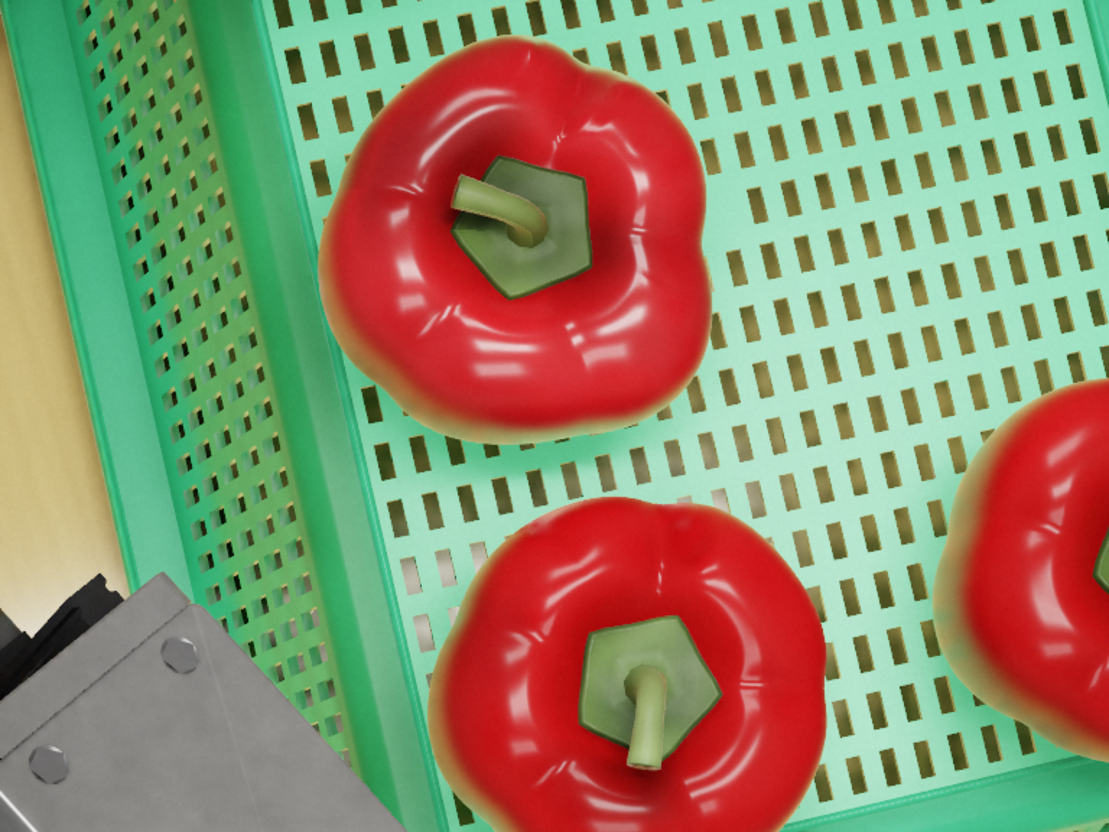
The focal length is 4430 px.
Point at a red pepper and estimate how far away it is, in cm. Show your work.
Pixel: (604, 633)
Edges: (435, 664), (825, 664)
Size in the image = 825 - 435 = 390 px
Actual size ~ 7.2 cm
Depth = focal length * actual size / size in the image = 4430 * 7.2 / 390 = 81.8 cm
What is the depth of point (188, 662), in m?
0.589
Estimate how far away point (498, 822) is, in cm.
81.5
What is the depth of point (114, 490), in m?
0.964
